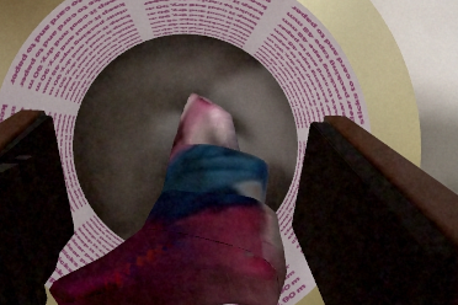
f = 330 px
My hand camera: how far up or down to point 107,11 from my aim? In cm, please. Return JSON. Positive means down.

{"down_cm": -2.9}

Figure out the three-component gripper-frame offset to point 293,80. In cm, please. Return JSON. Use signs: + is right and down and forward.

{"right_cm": 3.4, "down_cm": -0.7, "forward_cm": 4.7}

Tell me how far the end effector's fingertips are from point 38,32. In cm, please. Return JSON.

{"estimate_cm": 4.4}

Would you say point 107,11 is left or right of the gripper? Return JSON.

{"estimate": "left"}

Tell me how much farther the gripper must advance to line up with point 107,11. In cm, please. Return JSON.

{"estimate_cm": 3.4}

